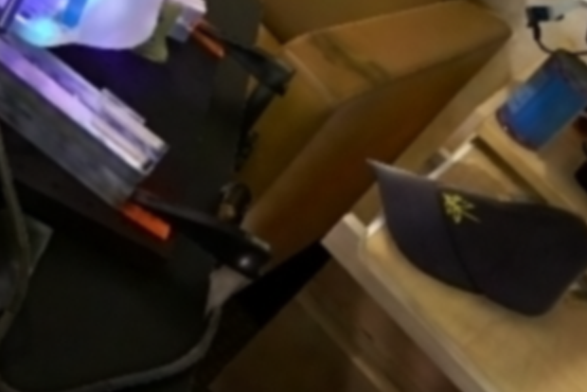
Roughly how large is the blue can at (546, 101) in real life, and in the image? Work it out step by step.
Physical size ≈ 13.2 cm
Endpoints: (510, 138), (585, 63)
Apparent size = √((585 − 510)² + (138 − 63)²) = 106 px
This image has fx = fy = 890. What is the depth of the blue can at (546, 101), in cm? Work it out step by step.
Distance from the camera = focal length × physical size ÷ apparent size = 890 × 13.2 ÷ 106 = 110.8 cm
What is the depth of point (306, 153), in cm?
110.0
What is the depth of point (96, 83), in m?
0.677
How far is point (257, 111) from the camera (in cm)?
83.5
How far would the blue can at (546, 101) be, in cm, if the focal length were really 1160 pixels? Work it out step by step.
Distance from the camera = focal length × physical size ÷ apparent size = 1160 × 13.2 ÷ 106 = 144.5 cm
